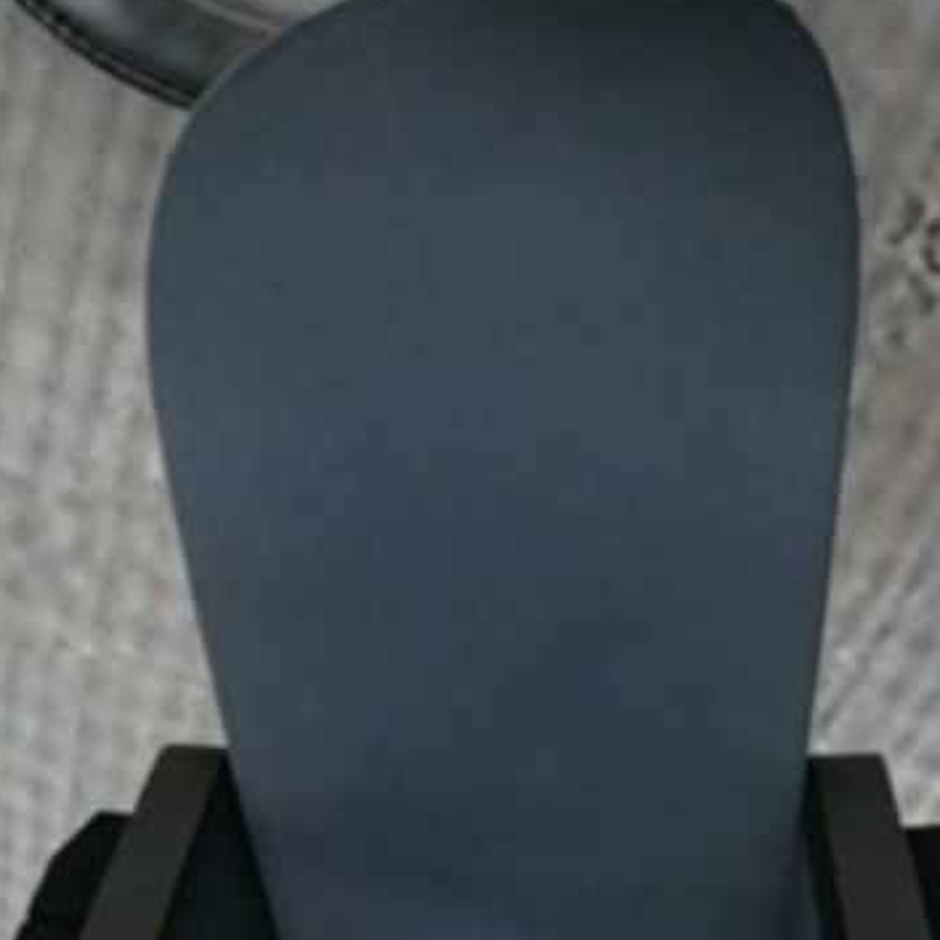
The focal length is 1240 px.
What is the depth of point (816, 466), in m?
0.066
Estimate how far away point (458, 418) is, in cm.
6.4
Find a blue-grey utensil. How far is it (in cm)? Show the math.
Location: (434, 705)
Opposite edges: (217, 711), (811, 711)
Size in the image = 811 - 217 = 594 px
Actual size ≈ 3.7 cm
Distance = focal length × actual size / size in the image = 1240 × 3.7 / 594 = 7.7 cm
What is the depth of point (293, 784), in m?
0.076
